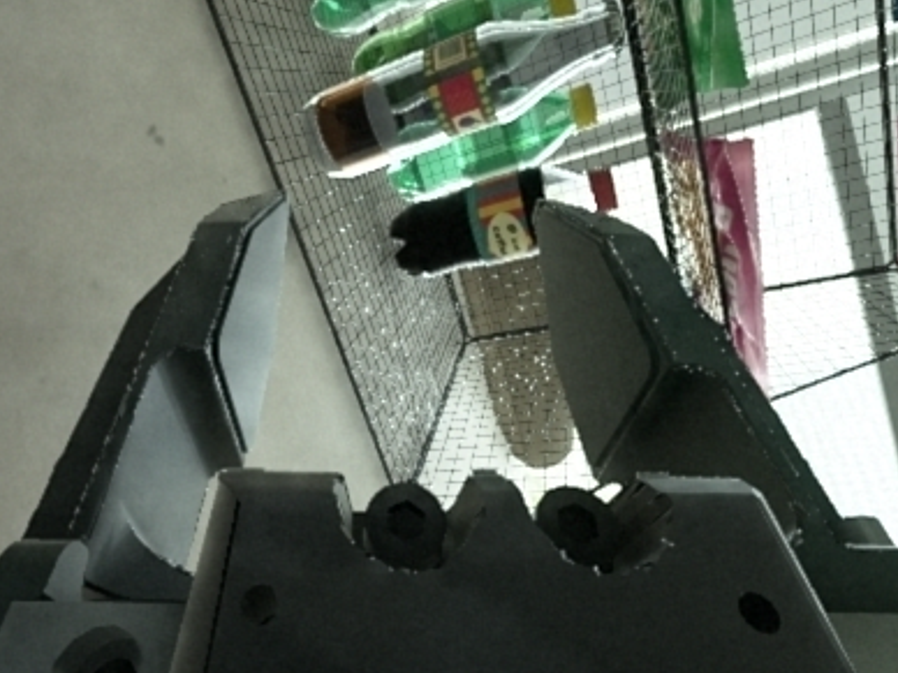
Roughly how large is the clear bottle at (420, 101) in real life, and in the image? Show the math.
Physical span ≈ 17.2 cm
Edges: (307, 147), (610, 26)
Apparent span = √((610 - 307)² + (147 - 26)²) = 326 px
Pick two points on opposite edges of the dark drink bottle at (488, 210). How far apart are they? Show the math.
Physical span ≈ 6.2 cm
Edges: (481, 180), (502, 263)
Apparent span = √((502 - 481)² + (263 - 180)²) = 86 px
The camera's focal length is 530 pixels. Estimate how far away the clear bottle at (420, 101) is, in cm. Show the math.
Distance = focal length × physical span / apparent span = 530 × 17.2 / 326 = 28.0 cm
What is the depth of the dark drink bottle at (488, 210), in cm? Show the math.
Distance = focal length × physical span / apparent span = 530 × 6.2 / 86 = 38.2 cm
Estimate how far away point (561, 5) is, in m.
0.363
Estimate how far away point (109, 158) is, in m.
0.189
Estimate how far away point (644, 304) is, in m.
0.067
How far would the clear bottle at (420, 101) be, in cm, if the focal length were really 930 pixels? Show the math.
Distance = focal length × physical span / apparent span = 930 × 17.2 / 326 = 49.1 cm
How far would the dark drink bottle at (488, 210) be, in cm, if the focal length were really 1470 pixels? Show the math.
Distance = focal length × physical span / apparent span = 1470 × 6.2 / 86 = 106.0 cm
